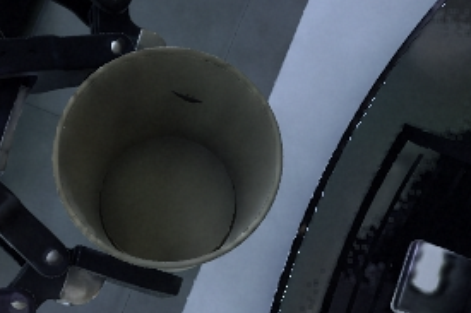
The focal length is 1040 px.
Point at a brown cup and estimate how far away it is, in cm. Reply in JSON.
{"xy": [149, 146], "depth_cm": 38.5}
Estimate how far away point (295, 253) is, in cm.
43.9
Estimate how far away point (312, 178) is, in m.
0.488
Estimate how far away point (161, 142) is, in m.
0.385
